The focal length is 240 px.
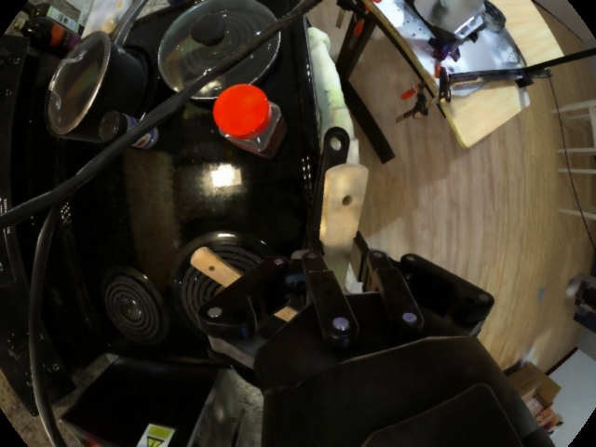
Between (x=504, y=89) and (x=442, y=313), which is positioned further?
(x=504, y=89)

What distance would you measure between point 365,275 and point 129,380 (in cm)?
62.2

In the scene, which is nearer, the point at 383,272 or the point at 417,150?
the point at 383,272

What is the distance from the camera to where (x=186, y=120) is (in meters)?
0.35

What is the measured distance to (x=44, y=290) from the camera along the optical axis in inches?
11.75

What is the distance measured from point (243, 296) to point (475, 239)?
1742 millimetres

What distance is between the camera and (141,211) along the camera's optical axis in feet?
1.22

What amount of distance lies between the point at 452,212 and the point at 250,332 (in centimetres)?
156.5

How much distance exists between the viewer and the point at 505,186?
127.1 centimetres

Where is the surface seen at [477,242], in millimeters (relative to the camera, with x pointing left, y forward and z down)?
(-1226, 1332, 131)

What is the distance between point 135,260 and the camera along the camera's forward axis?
38.5cm

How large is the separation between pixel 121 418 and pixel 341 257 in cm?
53.6

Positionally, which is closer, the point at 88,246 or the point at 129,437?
the point at 129,437

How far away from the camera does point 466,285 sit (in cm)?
9.6

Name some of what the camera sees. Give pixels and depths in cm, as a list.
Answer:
- burner element (127,306): 39.1 cm
- cookware (77,86): 20.0 cm

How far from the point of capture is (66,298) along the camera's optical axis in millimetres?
345

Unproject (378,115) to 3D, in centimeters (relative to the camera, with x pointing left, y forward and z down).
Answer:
(-44.9, 120.2, -60.5)

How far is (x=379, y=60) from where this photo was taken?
1144mm
